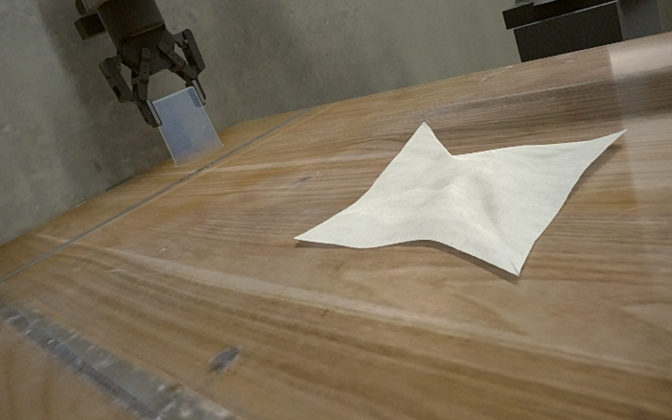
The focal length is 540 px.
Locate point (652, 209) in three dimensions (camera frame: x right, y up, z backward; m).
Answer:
(0.128, 0.000, -0.219)

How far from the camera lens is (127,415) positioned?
0.736 feet

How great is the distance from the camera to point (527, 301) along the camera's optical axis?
0.195m

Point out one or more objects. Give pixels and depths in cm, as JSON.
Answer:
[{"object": "white tissue", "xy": [529, 183], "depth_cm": 27.3}, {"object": "translucent cup", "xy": [176, 108], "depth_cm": 73.0}]

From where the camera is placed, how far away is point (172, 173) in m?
0.745

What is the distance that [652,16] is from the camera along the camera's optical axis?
0.753 meters

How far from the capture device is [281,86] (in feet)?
3.367

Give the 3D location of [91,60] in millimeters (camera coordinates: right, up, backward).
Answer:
(-368, 224, -807)

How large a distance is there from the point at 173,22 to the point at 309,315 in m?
0.781

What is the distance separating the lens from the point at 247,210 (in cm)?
43.6

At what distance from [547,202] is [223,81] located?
78.9 centimetres

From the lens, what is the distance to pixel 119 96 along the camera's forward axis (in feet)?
2.355

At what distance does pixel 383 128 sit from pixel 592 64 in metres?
0.185

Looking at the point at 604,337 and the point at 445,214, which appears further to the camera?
the point at 445,214

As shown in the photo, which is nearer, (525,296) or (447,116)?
(525,296)

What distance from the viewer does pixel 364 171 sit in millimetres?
414

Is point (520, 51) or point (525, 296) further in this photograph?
point (520, 51)

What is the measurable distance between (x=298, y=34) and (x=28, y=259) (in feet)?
2.193
